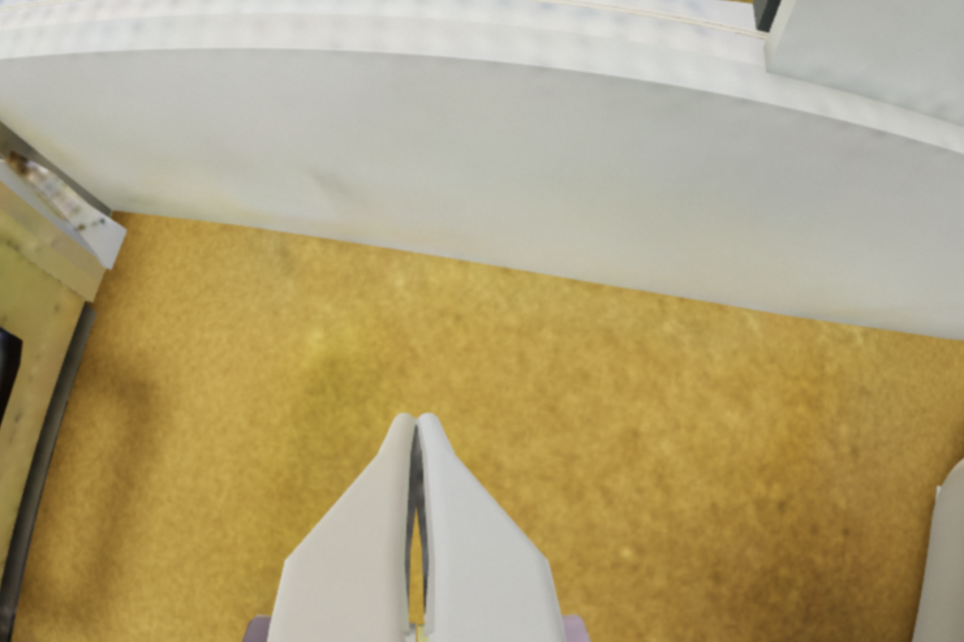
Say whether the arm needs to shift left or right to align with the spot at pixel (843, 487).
right

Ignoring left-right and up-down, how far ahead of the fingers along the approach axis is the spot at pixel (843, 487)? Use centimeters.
~24.1 cm

